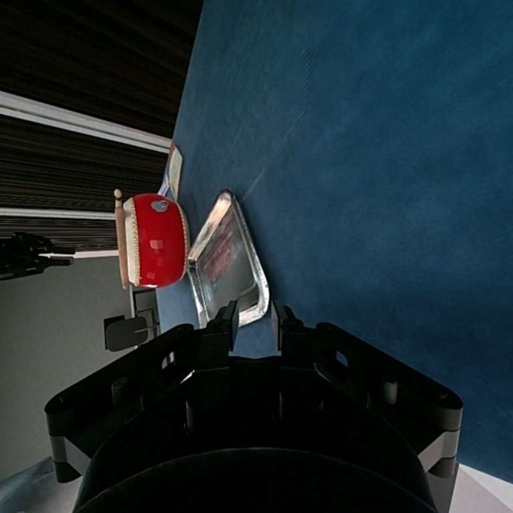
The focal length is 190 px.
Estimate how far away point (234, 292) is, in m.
0.281
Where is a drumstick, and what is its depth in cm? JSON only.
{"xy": [121, 238], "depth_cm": 39.7}
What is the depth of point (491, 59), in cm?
8.2
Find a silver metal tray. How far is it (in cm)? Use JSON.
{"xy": [231, 271], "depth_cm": 28.5}
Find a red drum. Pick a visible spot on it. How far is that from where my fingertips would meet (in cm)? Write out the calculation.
Where the fingertips would meet: pixel (255, 315), depth ≈ 14.9 cm
Red drum: pixel (162, 240), depth ≈ 38.4 cm
Forward = object depth − fingertip depth = 38.4 − 14.9 = 23.5 cm
Right of the fingertips ≈ -19.4 cm
Down from the fingertips ≈ -7.9 cm
Straight-line distance = √(forward² + right² + down²) = √(23.5² + (-19.4)² + (-7.9)²) = 31.5 cm
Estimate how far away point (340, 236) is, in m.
0.143
